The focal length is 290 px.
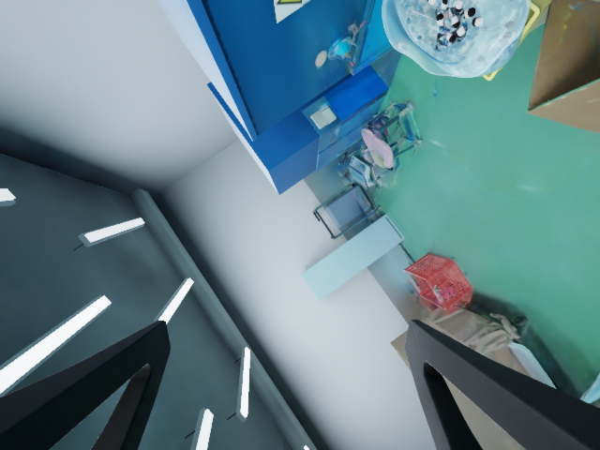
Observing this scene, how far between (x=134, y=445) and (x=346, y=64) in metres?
1.989

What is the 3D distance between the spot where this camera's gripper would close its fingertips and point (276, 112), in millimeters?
1775

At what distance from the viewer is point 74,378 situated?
64mm

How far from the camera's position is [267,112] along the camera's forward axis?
166.5cm

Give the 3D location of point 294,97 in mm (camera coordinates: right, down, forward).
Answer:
(-31, -757, 1709)

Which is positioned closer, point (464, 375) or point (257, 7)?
point (464, 375)

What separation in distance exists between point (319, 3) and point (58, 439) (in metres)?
1.458

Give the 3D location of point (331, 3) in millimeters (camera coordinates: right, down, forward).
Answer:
(132, -929, 1210)

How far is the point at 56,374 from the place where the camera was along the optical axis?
6.6cm

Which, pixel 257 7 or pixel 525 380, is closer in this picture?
pixel 525 380

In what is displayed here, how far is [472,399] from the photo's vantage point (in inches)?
2.86

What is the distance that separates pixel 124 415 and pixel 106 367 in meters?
0.025

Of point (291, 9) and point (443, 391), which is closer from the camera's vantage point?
point (443, 391)

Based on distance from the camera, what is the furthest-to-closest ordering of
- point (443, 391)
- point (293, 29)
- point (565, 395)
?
point (293, 29)
point (443, 391)
point (565, 395)

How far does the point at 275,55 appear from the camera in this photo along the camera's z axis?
1.280 m

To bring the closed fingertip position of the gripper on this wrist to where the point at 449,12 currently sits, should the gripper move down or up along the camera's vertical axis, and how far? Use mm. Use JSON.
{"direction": "up", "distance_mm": 694}

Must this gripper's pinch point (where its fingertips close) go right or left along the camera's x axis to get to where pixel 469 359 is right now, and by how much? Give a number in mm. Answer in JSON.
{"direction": "right", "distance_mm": 48}

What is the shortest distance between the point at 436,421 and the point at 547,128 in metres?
1.950

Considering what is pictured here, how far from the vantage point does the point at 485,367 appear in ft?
0.232

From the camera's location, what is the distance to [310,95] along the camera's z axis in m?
1.812

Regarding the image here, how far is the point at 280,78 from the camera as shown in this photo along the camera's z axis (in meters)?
1.455

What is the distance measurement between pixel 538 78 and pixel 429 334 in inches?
41.46

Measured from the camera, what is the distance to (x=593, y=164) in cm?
139.9

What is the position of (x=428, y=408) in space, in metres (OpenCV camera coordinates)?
(0.042, 0.059, 0.093)

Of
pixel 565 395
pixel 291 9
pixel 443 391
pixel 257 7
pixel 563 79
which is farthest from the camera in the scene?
pixel 291 9

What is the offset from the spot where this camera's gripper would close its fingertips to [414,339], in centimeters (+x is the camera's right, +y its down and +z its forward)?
(4.5, 0.0, -0.6)

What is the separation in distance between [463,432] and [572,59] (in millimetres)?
1153
